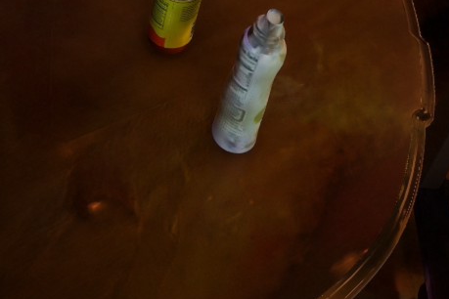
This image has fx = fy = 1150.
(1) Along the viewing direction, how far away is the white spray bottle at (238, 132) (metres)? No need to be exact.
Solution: 1.3 metres
